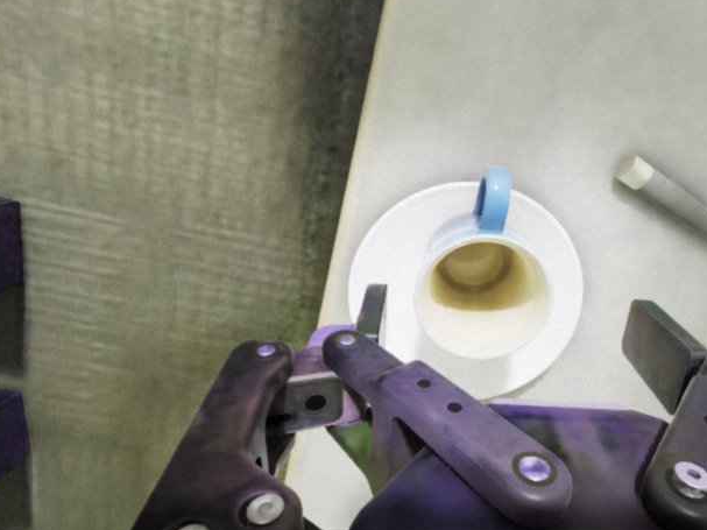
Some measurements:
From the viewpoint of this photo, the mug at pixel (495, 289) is 0.24 m away.
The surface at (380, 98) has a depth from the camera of 0.24 m.
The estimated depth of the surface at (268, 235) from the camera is 0.76 m.
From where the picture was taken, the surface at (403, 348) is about 0.28 m away.
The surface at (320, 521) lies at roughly 0.35 m from the camera.
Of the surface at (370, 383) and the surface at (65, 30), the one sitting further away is the surface at (65, 30).
